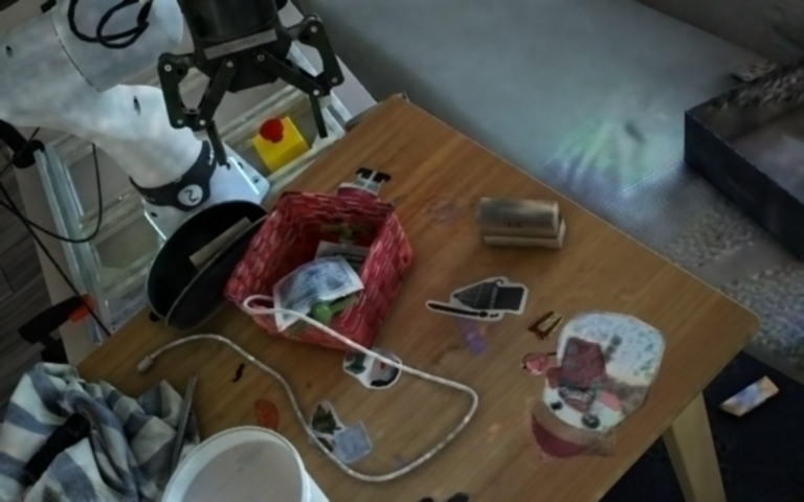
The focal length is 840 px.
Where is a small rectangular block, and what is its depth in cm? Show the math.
Position in the image: (543, 210)
Edges: (476, 211), (557, 216)
Size in pixels = √((557 − 476)² + (216 − 211)²) = 81 px
Real size ≈ 7.7 cm
Depth = focal length × real size / size in pixels = 840 × 7.7 / 81 = 79.9 cm
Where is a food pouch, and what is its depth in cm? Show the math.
Position in the image: (327, 282)
Edges: (274, 305), (350, 267)
Size in pixels = √((350 − 274)² + (305 − 267)²) = 85 px
Real size ≈ 7.7 cm
Depth = focal length × real size / size in pixels = 840 × 7.7 / 85 = 76.1 cm
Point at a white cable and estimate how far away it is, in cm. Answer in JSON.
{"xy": [147, 361], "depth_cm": 87.5}
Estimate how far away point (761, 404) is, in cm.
119.4
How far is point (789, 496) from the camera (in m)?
1.112
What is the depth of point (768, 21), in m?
1.665
